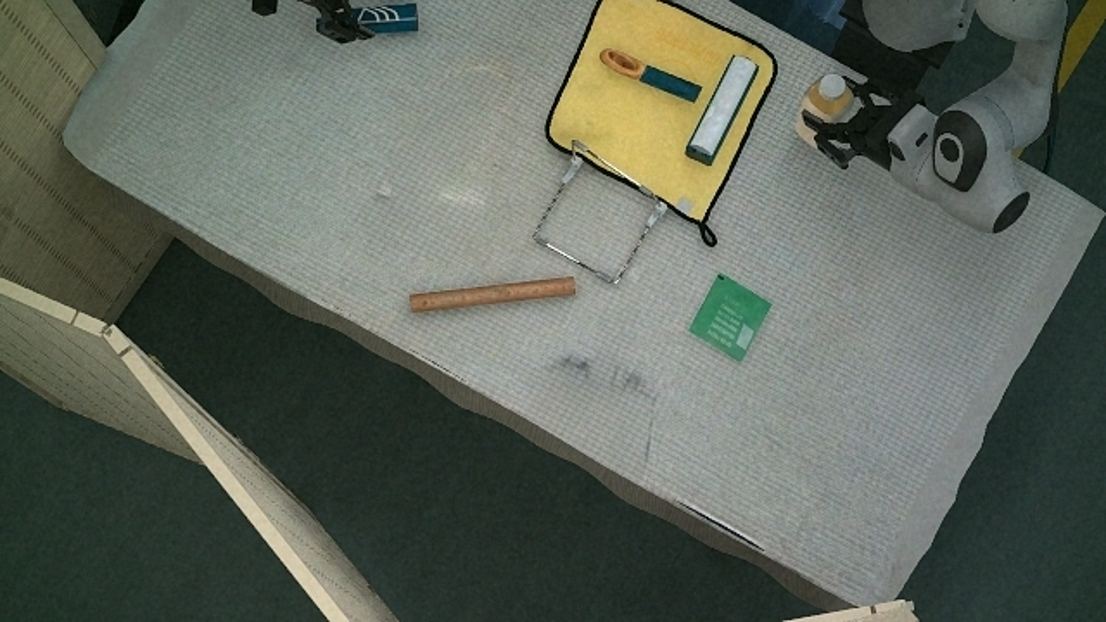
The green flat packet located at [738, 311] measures 9 cm across.
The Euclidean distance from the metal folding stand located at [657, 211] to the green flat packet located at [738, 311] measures 19 cm.
